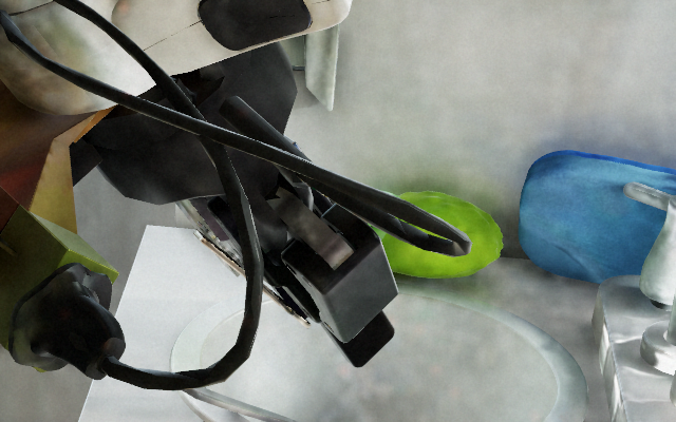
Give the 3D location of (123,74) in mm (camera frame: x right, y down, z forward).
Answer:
(-64, -41, 566)

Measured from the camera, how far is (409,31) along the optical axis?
83.1 cm

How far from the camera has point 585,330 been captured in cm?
80.4

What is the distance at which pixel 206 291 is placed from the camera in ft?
2.658

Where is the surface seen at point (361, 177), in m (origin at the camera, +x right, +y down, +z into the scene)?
(0.011, -0.015, 0.859)

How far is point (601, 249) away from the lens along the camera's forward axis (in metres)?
0.834

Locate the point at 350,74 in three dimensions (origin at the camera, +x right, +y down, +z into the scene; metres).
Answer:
(0.005, -0.061, 0.840)

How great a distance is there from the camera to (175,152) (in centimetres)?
60.2

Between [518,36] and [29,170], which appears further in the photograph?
[518,36]

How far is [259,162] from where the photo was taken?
0.617 meters

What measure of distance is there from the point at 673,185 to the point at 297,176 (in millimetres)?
291

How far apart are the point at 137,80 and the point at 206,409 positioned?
0.595ft

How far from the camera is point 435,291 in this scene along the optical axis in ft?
2.702

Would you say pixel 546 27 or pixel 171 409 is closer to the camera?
pixel 171 409

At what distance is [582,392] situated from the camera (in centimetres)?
74.7

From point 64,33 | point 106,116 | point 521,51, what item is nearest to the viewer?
point 64,33

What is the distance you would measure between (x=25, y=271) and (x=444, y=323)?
30.5 cm

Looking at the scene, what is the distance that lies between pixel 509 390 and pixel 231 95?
250 mm

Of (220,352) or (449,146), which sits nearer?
(220,352)

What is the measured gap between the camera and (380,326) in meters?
0.710

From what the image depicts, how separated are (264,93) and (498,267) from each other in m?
0.273

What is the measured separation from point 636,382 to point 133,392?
0.193 m

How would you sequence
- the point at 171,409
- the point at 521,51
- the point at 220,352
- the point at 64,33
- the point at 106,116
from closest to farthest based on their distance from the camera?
the point at 64,33
the point at 106,116
the point at 171,409
the point at 220,352
the point at 521,51
